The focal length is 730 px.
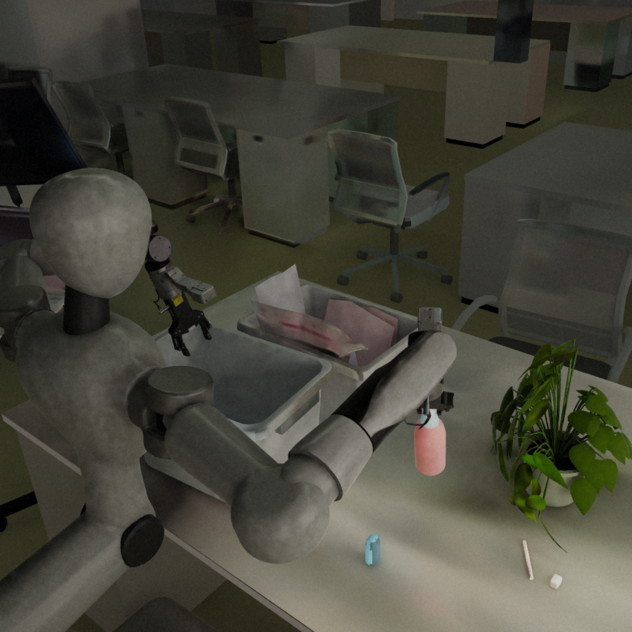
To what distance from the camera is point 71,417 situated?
3.959 feet

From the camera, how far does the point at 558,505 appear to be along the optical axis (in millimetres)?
1567

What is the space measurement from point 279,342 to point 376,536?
54.3 cm

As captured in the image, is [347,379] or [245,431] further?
[347,379]

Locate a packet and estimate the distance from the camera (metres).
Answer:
(332, 339), 1.672 metres

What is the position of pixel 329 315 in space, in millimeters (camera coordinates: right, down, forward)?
(37, -1, 1961)

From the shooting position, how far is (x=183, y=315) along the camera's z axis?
1656mm

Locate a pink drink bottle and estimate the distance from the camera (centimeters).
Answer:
(431, 461), 143.7 centimeters

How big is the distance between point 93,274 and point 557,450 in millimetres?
1031

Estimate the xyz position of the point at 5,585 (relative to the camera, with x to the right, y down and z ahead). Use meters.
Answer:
(-0.561, 0.487, 1.315)

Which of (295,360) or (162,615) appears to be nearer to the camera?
(295,360)

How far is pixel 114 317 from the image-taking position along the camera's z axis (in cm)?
128.6

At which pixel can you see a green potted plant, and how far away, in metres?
(555, 452), 1.569 metres

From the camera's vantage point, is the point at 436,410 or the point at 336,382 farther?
the point at 336,382

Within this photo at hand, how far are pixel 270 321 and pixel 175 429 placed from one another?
731mm

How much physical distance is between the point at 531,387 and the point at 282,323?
59.4cm

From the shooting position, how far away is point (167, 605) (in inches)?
76.51

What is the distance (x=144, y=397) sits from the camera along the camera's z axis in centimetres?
114.1

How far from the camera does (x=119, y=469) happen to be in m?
1.35

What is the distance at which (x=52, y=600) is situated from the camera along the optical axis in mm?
1311

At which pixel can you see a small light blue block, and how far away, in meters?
(376, 548), 1.428 meters
